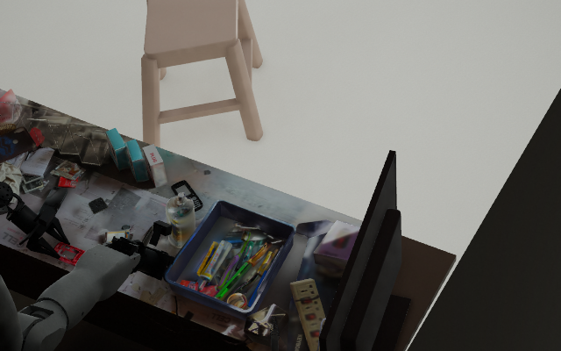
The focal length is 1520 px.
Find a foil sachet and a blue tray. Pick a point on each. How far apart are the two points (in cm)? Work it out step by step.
Foil sachet: pixel (70, 173), depth ~ 411.2 cm
Blue tray: pixel (214, 225), depth ~ 395.5 cm
Gap across the image ~ 41.8 cm
Depth gap = 411.2 - 395.5 = 15.7 cm
Distance = sqrt(gap across the image**2 + depth gap**2) = sqrt(41.8**2 + 15.7**2) = 44.7 cm
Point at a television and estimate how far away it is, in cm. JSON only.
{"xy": [379, 239], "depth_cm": 358.6}
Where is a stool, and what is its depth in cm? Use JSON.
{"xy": [170, 46], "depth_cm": 492.9}
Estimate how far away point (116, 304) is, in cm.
458.9
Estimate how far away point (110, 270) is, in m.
3.553
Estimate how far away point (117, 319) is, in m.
4.661
